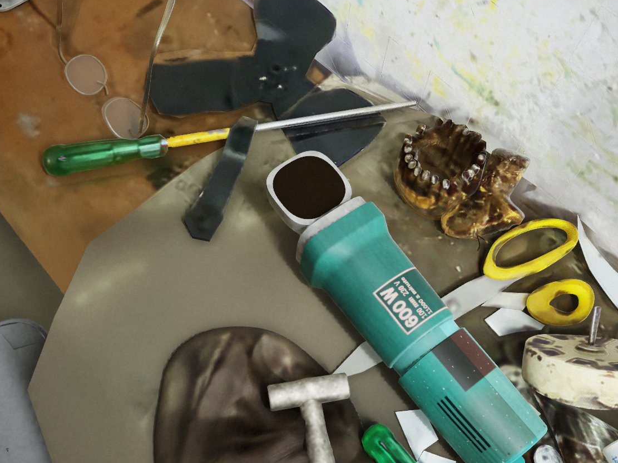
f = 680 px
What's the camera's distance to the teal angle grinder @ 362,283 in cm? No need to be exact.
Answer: Measured from the camera, the teal angle grinder @ 362,283 is 53 cm away.
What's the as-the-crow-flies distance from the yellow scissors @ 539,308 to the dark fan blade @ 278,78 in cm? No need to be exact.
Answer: In the real scene, the yellow scissors @ 539,308 and the dark fan blade @ 278,78 are separated by 34 cm, point to point.
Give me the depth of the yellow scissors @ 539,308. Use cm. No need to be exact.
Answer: The yellow scissors @ 539,308 sits 59 cm from the camera.
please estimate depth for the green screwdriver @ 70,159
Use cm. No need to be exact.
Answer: From where the picture was taken, the green screwdriver @ 70,159 is about 62 cm away.
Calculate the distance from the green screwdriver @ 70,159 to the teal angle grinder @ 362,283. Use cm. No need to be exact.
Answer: Between the green screwdriver @ 70,159 and the teal angle grinder @ 362,283, the distance is 30 cm.
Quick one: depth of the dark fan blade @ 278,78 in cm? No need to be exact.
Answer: The dark fan blade @ 278,78 appears at a camera distance of 70 cm.
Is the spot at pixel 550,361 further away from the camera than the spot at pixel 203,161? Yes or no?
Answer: no
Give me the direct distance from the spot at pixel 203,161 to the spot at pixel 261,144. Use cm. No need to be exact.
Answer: The 3D distance between the spot at pixel 203,161 and the spot at pixel 261,144 comes to 6 cm.
